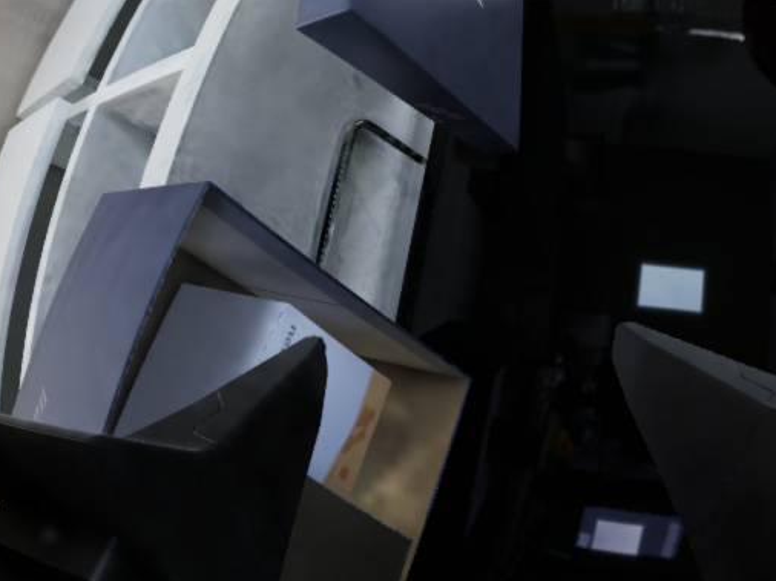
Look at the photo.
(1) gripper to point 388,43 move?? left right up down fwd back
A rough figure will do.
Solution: left by 3cm, then up by 9cm, then forward by 14cm
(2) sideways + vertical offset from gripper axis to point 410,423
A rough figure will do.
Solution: left by 2cm, then down by 19cm
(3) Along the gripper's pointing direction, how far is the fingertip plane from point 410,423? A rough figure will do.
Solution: 21cm
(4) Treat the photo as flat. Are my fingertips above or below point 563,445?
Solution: above
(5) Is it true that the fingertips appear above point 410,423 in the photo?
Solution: yes
